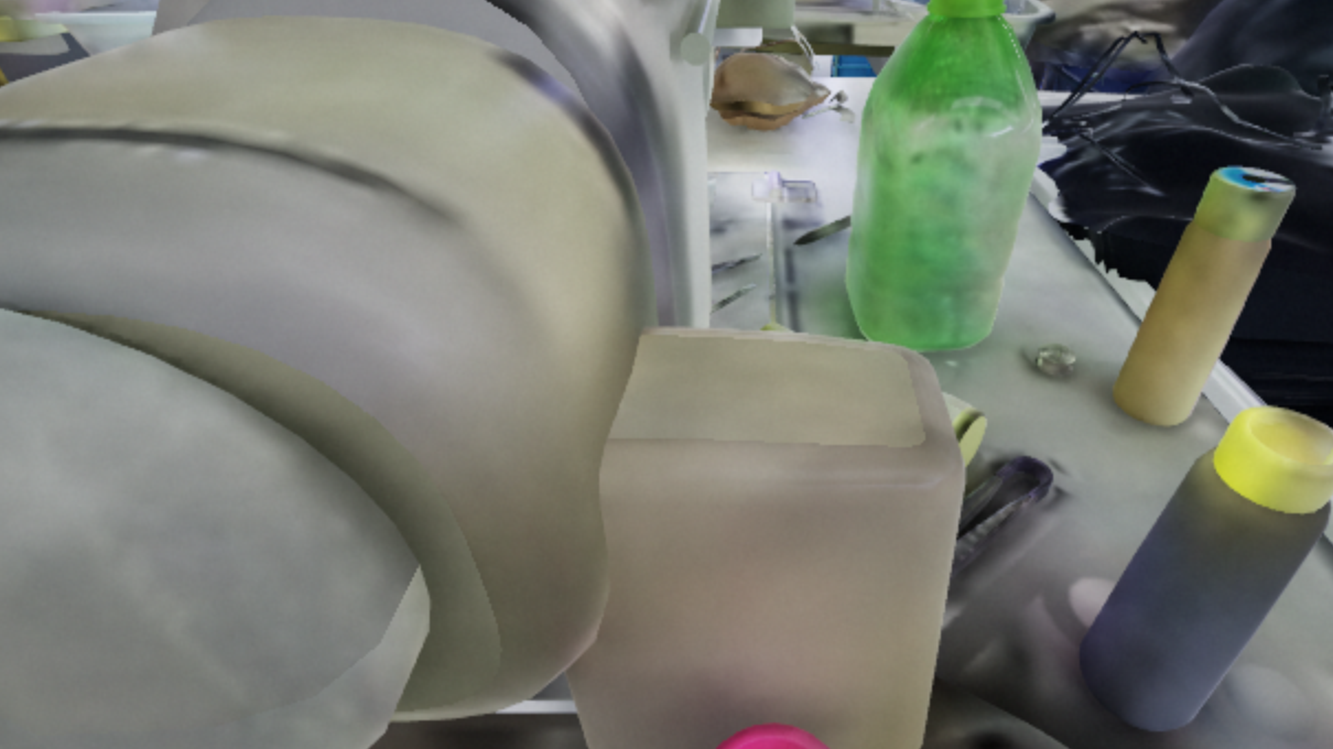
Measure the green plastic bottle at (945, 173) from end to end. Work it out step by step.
Physical size ≈ 16.7 cm
Opposite edges: (926, 350), (963, 17)
Size in pixels = √((963 − 926)² + (350 − 17)²) = 335 px
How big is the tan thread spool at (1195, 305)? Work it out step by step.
Physical size ≈ 12.5 cm
Opposite edges: (1142, 420), (1260, 169)
Size in pixels = √((1260 − 1142)² + (420 − 169)²) = 277 px
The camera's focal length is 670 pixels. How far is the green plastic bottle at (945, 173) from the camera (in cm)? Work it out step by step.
Depth = focal length × physical size / size in pixels = 670 × 16.7 / 335 = 33.4 cm
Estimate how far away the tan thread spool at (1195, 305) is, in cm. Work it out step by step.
Depth = focal length × physical size / size in pixels = 670 × 12.5 / 277 = 30.2 cm
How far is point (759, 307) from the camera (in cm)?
42.8
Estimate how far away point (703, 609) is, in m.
0.111
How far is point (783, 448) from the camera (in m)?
0.099
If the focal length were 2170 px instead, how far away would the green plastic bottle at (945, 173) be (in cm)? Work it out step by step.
Depth = focal length × physical size / size in pixels = 2170 × 16.7 / 335 = 108.2 cm
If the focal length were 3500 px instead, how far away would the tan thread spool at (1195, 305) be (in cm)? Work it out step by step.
Depth = focal length × physical size / size in pixels = 3500 × 12.5 / 277 = 157.9 cm
